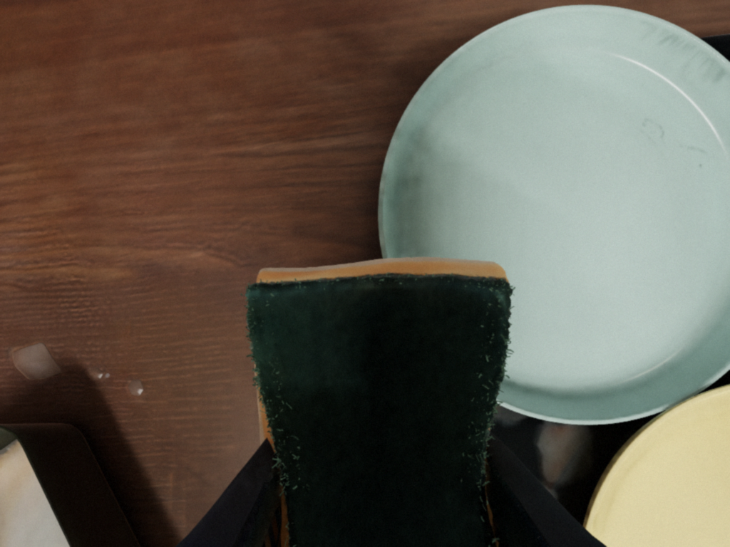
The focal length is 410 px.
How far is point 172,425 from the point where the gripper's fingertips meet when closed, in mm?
176

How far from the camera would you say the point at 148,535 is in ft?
0.73

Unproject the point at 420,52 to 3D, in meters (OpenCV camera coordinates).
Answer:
(0.032, -0.129, 0.242)

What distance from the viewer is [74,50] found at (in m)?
0.27

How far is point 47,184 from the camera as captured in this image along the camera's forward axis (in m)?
0.26

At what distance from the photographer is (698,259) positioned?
0.660 ft

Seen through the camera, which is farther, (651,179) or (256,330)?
(651,179)

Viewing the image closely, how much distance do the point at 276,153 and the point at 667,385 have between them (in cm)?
23.3

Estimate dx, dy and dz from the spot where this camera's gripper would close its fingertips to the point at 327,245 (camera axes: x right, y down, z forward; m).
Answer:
(-0.025, -0.057, 0.135)

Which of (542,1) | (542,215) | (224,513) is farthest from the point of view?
(542,1)

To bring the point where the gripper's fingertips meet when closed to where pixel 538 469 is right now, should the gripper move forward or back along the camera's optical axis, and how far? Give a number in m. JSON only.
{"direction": "forward", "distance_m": 0.104}

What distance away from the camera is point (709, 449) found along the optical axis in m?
0.19

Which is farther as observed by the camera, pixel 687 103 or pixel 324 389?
pixel 687 103

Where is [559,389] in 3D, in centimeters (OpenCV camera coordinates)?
(9.3, 5.6, 19.8)

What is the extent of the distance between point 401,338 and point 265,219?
0.587ft

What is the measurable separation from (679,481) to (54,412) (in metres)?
0.33

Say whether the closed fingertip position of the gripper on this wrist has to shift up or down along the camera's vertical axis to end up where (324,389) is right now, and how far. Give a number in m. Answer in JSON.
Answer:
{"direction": "up", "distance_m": 0.020}

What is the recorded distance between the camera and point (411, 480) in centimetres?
8.0

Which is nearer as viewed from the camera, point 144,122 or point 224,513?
point 224,513

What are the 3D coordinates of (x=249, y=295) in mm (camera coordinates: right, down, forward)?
(-20, 4, 73)

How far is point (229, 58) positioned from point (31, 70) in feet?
0.45

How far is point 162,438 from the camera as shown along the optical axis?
0.23m

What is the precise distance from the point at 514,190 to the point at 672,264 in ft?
0.28

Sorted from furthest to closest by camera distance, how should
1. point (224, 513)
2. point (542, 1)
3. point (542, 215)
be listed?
point (542, 1)
point (542, 215)
point (224, 513)

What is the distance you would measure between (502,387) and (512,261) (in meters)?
0.06

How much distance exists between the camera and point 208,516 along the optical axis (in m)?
0.06

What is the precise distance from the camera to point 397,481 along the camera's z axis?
0.264ft
